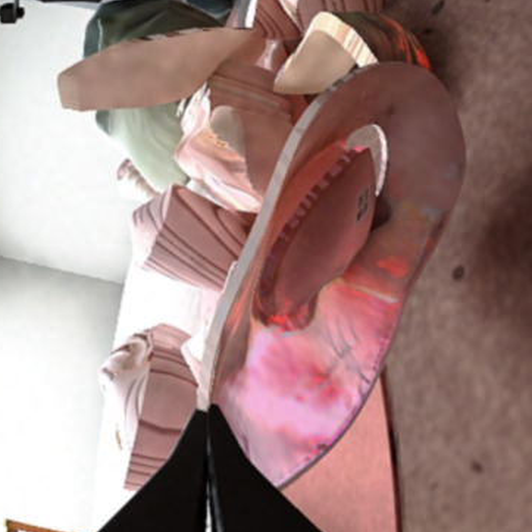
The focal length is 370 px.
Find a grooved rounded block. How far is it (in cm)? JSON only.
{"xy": [177, 221], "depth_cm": 59.5}
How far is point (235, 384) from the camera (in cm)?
15.5
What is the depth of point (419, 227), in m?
0.21
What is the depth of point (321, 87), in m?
0.45
